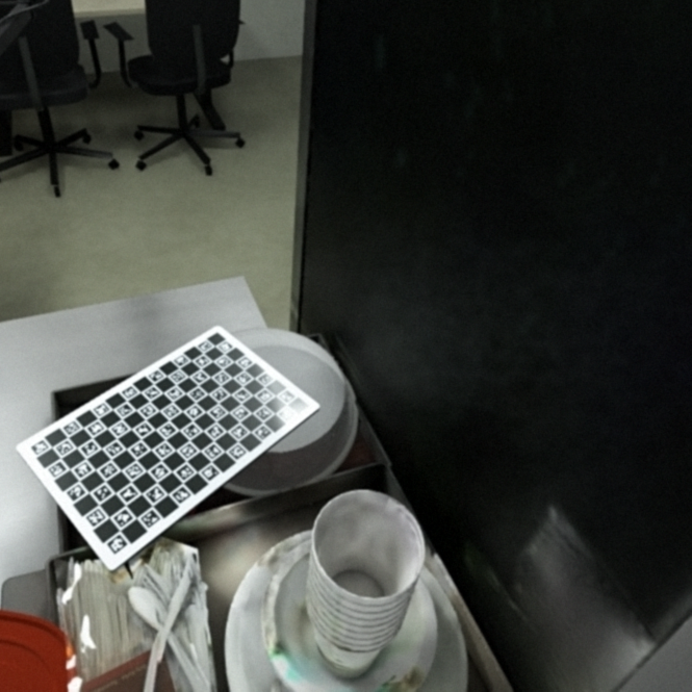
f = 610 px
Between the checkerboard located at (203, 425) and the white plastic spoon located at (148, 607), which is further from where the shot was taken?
the checkerboard
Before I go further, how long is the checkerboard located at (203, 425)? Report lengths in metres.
0.298 m
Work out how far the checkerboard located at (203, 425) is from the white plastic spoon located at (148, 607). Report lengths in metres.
0.216 m
